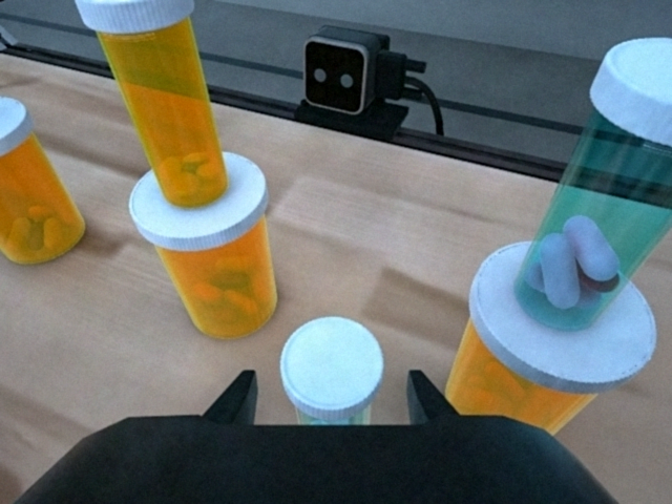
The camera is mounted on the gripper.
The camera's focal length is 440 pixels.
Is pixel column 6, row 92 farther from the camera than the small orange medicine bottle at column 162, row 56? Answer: Yes.
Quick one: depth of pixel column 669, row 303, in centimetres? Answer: 19.6 centimetres.
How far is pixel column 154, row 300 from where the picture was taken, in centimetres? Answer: 20.1 centimetres.
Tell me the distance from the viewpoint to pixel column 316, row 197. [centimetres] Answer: 24.8 centimetres.
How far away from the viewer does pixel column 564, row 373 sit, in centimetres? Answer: 10.3 centimetres.
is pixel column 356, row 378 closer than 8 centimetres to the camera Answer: No.
